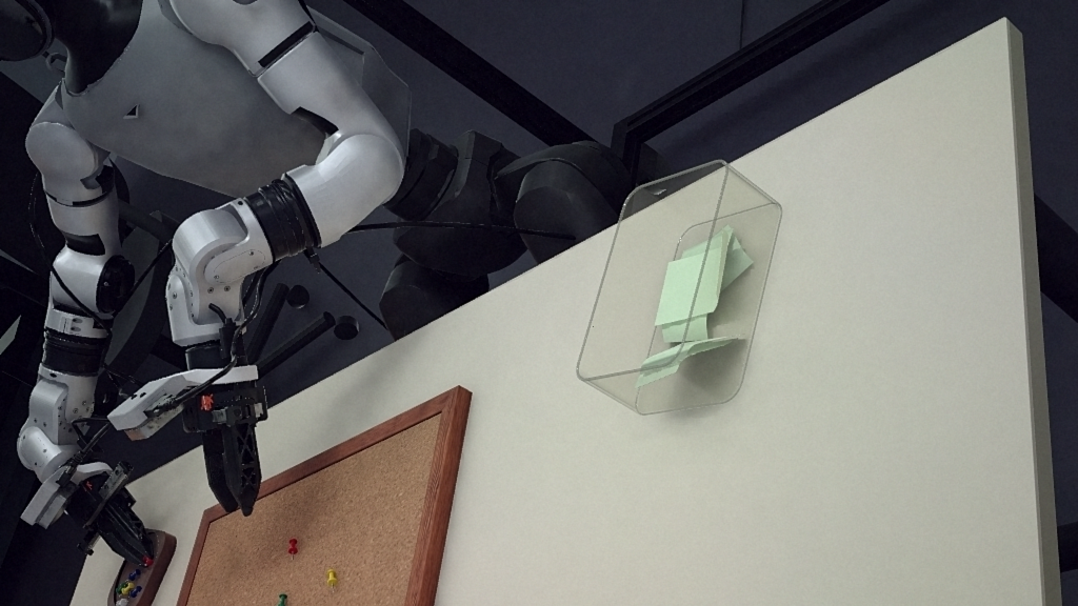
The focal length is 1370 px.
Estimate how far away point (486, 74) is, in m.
2.250
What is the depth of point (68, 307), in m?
1.438
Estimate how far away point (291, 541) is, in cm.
117.2
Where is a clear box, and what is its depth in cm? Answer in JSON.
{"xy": [726, 265], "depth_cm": 85.9}
